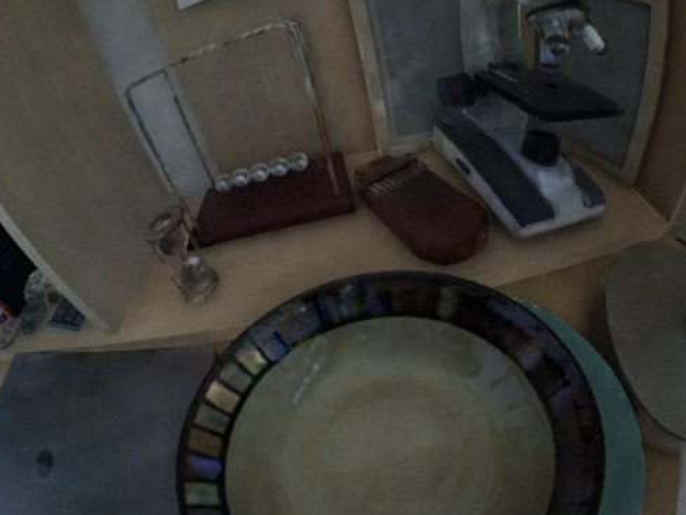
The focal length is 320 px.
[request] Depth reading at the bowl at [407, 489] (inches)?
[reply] Approx. 5.3 in.
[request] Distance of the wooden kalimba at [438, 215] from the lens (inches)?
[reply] Approx. 9.7 in.
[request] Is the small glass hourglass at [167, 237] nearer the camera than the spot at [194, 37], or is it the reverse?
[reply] The small glass hourglass at [167, 237].
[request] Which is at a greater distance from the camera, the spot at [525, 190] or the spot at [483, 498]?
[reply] The spot at [525, 190].
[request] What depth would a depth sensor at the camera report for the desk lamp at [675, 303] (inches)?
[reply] Approx. 5.7 in.
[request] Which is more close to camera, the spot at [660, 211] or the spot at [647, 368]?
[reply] The spot at [647, 368].
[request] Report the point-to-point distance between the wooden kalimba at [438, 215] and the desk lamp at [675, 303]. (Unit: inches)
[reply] Approx. 8.5 in.
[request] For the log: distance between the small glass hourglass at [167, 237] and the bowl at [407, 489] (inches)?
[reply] Approx. 9.2 in.
